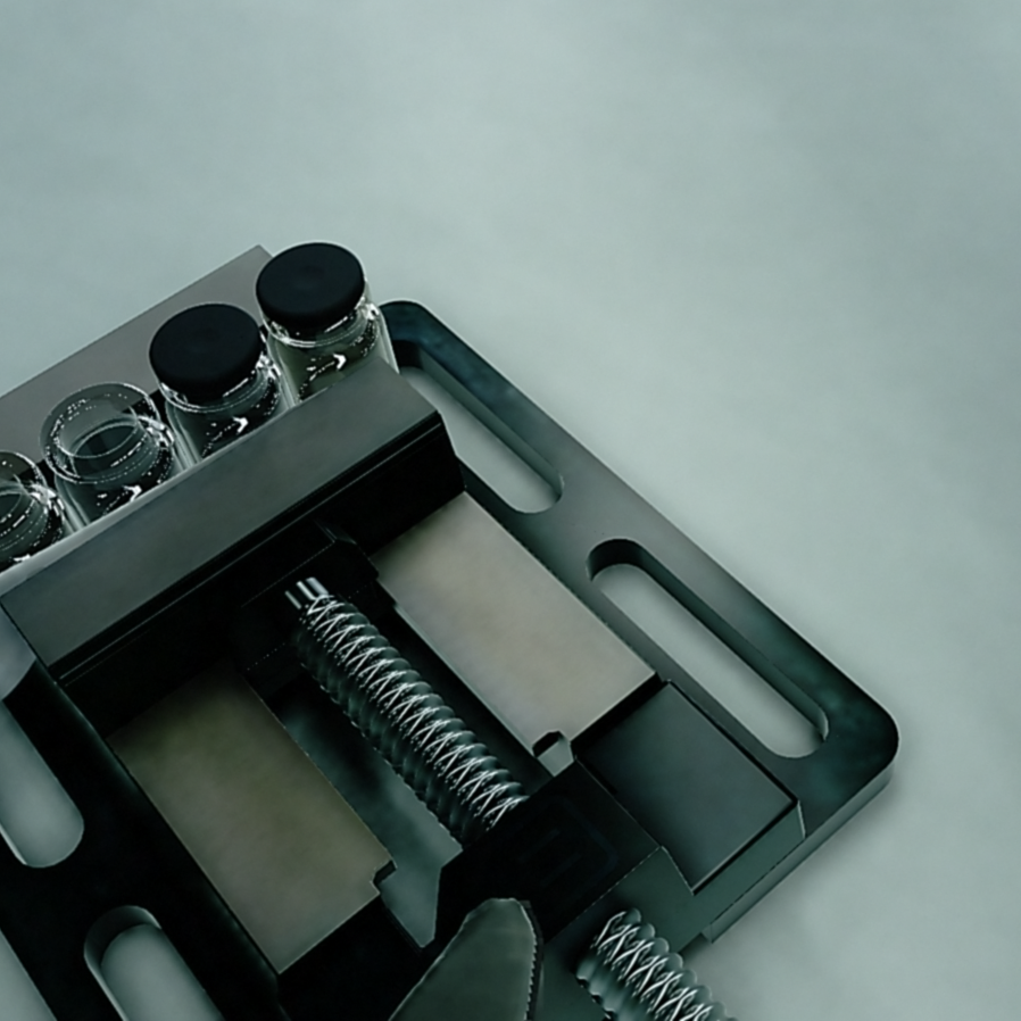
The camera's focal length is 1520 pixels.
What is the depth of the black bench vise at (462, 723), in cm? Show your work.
Physical size ~ 13.6 cm
Edge pixels: (38, 990), (717, 563)
Size in pixels = sqrt((717 - 38)**2 + (990 - 563)**2) = 802 px
Distance = focal length * physical size / size in pixels = 1520 * 13.6 / 802 = 25.8 cm
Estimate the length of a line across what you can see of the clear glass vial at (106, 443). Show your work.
Physical size ~ 1.9 cm
Edge pixels: (54, 474), (159, 414)
Size in pixels = sqrt((159 - 54)**2 + (474 - 414)**2) = 121 px
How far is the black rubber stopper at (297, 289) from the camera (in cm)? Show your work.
Physical size ~ 1.9 cm
Edge pixels: (258, 303), (362, 268)
Size in pixels = sqrt((362 - 258)**2 + (303 - 268)**2) = 110 px
Distance = focal length * physical size / size in pixels = 1520 * 1.9 / 110 = 26.3 cm
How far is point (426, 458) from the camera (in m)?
0.268
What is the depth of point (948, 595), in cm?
28.8
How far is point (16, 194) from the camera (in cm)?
37.9
